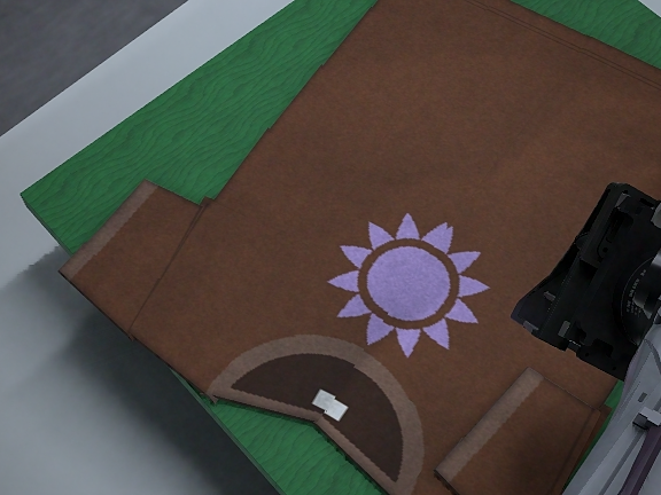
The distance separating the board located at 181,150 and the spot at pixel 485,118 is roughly 23.8 centimeters.
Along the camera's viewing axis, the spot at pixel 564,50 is 104.9 centimeters out.
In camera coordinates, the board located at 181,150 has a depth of 102.9 centimeters.
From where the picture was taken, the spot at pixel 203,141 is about 103.2 centimeters away.
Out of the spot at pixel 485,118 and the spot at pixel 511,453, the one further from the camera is the spot at pixel 485,118.
